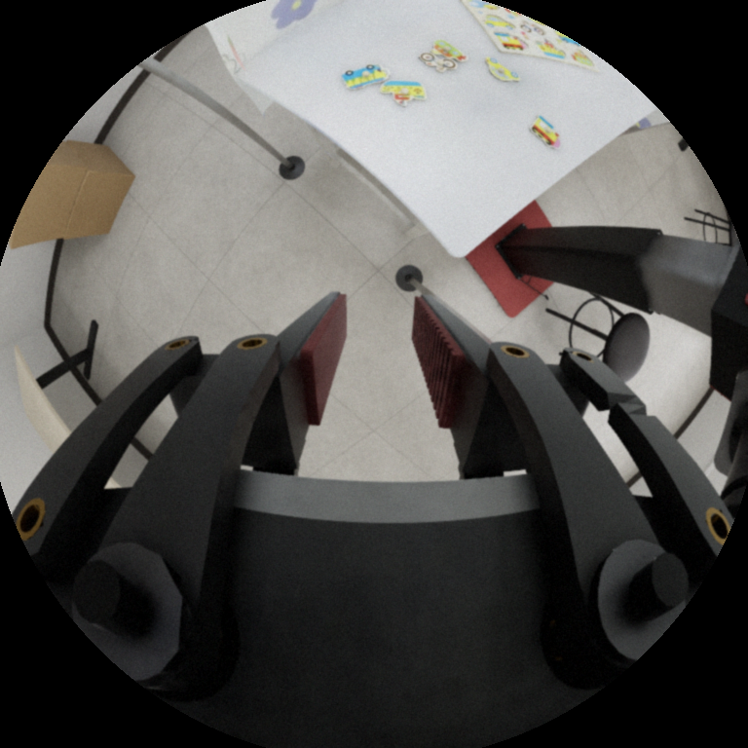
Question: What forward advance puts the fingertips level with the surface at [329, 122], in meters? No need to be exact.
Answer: 0.34 meters

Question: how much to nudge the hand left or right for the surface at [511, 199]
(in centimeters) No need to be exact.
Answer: Right by 23 centimeters

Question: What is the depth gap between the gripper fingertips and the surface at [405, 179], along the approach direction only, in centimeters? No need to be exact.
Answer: 33 centimeters

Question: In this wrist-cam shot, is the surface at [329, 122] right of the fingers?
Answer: No

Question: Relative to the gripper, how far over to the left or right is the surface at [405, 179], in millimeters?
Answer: Right by 44 millimeters

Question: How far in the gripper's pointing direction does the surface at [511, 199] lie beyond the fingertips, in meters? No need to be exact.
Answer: 0.33 meters

